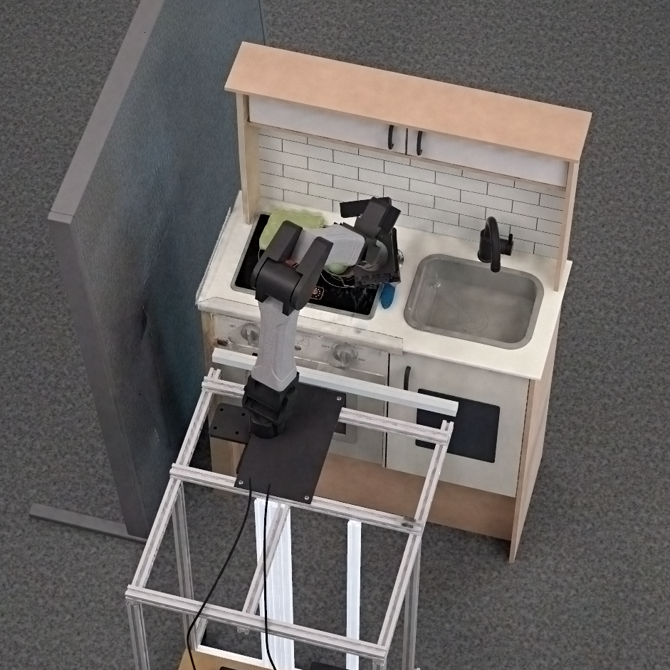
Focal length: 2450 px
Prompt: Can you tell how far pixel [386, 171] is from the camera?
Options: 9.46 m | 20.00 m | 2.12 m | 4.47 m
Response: 4.47 m

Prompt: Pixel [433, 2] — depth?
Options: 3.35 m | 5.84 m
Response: 5.84 m

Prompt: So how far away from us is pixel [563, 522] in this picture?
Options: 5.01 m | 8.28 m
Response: 5.01 m

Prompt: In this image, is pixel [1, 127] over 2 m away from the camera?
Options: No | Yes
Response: Yes

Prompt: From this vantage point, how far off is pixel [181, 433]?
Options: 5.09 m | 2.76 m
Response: 5.09 m

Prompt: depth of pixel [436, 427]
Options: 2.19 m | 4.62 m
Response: 4.62 m

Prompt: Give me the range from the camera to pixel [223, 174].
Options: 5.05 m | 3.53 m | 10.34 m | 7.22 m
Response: 5.05 m

